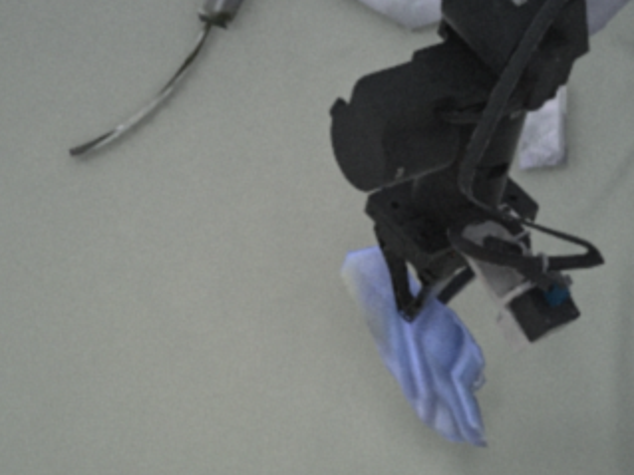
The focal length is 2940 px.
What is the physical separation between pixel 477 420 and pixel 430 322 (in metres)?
0.07

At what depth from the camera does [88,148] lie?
7.361 feet

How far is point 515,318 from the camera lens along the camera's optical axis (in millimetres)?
1883

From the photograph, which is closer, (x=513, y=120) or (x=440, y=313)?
(x=513, y=120)

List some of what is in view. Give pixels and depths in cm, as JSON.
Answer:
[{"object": "light blue cloth", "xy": [440, 348], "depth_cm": 196.2}]

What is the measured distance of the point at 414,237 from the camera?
1886 mm

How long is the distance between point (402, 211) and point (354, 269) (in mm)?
110

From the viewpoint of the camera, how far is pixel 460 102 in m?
1.80

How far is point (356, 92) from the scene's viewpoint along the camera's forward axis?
1.80 m

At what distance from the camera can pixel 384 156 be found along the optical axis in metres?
1.79

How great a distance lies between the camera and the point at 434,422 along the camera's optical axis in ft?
6.58

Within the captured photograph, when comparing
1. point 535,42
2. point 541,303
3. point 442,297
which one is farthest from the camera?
point 442,297

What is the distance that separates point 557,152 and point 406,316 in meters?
0.27

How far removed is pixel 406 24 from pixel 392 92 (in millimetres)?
499

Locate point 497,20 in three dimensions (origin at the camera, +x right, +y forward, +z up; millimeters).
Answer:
(109, 1785, 131)

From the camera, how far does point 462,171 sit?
1.75 m

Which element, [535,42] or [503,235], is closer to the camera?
[535,42]

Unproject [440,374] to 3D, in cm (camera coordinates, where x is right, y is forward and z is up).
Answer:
(8.2, 196.2, -9.1)
